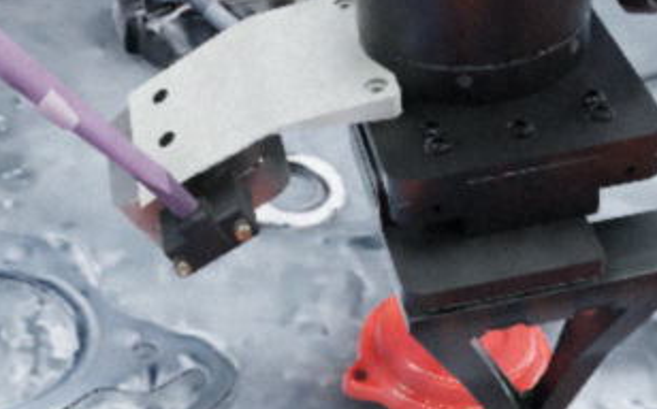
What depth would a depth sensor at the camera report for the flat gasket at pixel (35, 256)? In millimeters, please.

442 mm.

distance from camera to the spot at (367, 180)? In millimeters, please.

316 mm.

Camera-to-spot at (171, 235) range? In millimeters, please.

321 mm.

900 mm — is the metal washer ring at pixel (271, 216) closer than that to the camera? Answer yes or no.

Yes.

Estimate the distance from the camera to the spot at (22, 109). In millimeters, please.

510 mm.

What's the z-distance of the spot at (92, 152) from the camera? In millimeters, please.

493 mm.

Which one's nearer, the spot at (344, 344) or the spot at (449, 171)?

The spot at (449, 171).

